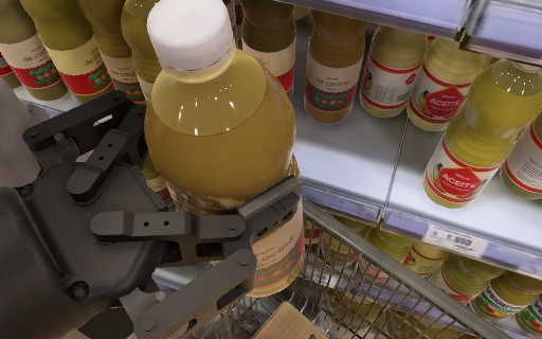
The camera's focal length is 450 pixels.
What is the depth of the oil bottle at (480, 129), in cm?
50.4
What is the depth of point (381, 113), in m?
0.711
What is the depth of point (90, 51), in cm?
65.3
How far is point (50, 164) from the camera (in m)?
0.237
